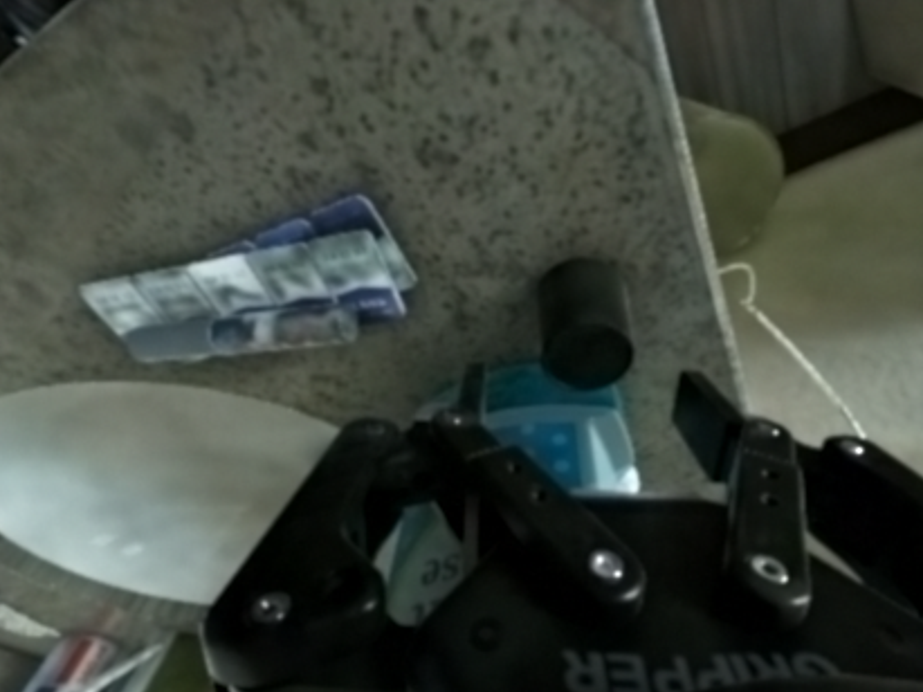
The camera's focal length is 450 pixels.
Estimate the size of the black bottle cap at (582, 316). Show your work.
Real size ≈ 6.1 cm
Endpoints: (577, 256), (590, 390)
Size in the image = √((590 - 577)² + (390 - 256)²) = 135 px
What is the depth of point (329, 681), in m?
0.063
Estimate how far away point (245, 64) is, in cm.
16.0
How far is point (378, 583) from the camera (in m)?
0.069
